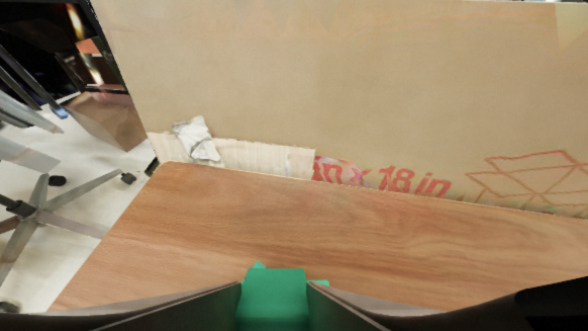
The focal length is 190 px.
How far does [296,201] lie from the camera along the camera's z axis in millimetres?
212

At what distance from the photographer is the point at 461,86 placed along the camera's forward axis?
169 mm

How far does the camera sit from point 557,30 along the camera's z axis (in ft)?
0.464

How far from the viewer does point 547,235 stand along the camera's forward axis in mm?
201

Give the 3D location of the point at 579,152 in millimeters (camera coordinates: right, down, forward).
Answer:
(261, -13, 190)

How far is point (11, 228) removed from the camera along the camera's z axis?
765mm

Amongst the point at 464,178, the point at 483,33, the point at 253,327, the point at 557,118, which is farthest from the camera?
the point at 464,178

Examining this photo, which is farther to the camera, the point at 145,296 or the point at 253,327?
the point at 145,296

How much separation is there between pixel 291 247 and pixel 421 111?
0.577 feet

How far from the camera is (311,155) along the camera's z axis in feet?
0.758

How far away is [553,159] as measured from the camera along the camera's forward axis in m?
0.198

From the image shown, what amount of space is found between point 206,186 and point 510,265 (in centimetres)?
30.0

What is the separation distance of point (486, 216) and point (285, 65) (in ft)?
0.833

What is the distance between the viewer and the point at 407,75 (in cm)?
16.9

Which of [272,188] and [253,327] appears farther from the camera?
[272,188]

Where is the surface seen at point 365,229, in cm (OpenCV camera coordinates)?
(6.9, 6.2, 19.6)
